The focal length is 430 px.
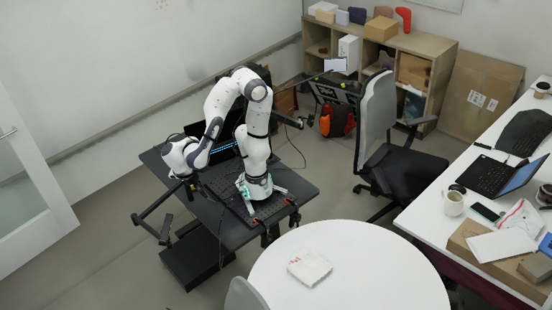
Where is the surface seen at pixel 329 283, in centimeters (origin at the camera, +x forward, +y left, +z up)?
(199.4, -24.7, -59.6)

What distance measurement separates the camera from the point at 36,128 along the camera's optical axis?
311.5 cm

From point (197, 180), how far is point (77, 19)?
1.75 metres

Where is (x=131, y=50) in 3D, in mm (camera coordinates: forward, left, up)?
(3380, 1134, 819)

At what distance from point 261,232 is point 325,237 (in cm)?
32.7

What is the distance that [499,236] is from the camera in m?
2.01

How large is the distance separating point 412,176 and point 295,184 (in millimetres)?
905

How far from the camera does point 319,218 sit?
3.28m

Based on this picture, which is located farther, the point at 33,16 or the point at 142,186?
the point at 142,186

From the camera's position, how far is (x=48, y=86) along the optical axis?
305.2cm

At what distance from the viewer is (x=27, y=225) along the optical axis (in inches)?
120.48

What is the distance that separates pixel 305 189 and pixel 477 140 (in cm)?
117.4

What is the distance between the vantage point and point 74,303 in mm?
2878

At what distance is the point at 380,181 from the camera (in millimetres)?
2637

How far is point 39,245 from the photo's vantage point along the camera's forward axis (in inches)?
125.64

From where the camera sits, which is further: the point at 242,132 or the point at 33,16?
the point at 33,16

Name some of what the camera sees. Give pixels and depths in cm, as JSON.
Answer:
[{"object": "desk chair", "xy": [379, 96], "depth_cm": 281.5}, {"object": "phone", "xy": [491, 216], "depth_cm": 221.3}, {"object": "bag", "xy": [336, 119], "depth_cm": 382.3}, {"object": "black laptop", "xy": [501, 178], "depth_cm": 241.0}, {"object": "white paper packet", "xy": [502, 239], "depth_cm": 199.0}]

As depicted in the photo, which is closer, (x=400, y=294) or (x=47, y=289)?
(x=400, y=294)
